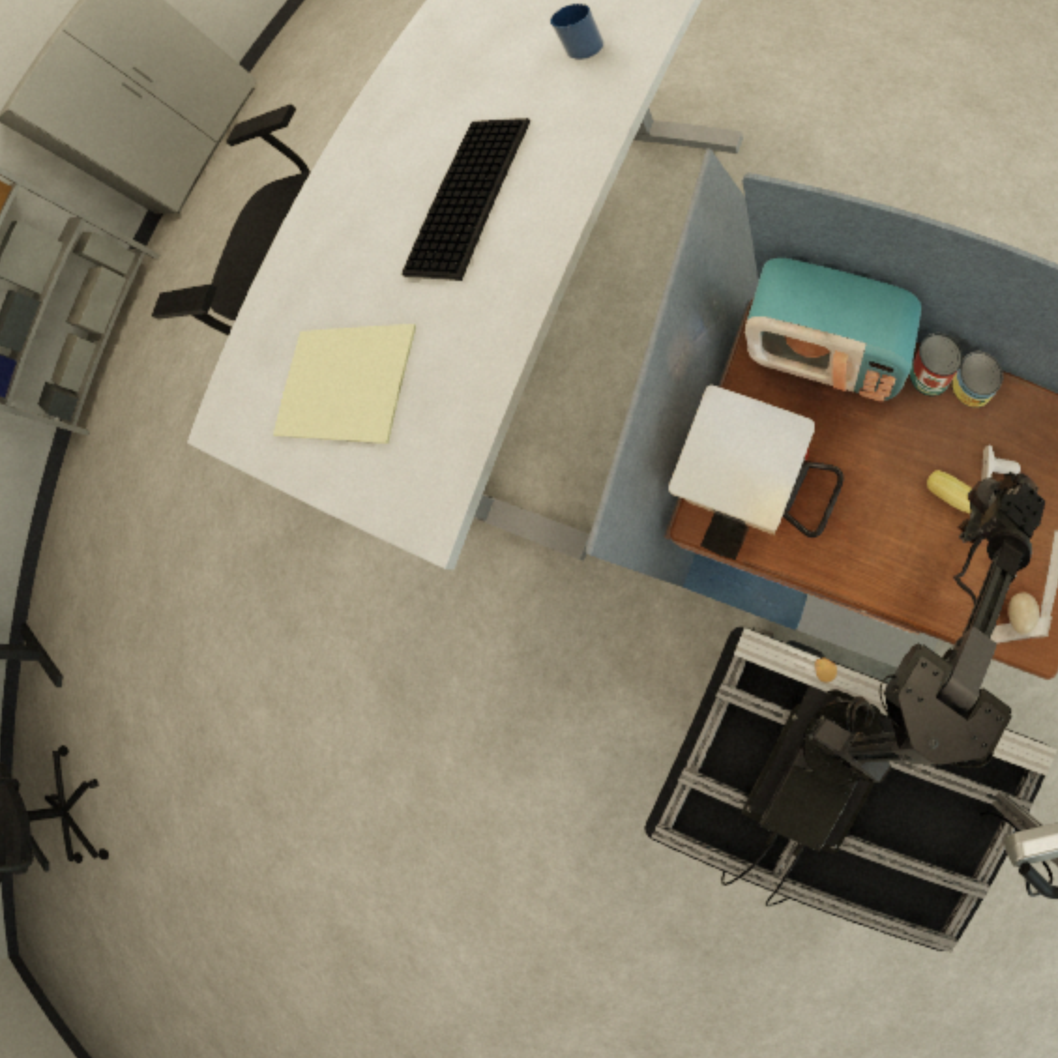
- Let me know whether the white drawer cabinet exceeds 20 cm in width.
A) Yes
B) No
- B
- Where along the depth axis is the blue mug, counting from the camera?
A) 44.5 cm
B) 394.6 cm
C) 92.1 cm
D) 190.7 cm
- C
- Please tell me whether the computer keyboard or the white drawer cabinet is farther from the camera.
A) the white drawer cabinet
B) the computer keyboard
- B
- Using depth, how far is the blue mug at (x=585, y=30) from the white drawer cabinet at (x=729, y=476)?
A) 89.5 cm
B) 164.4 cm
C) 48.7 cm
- A
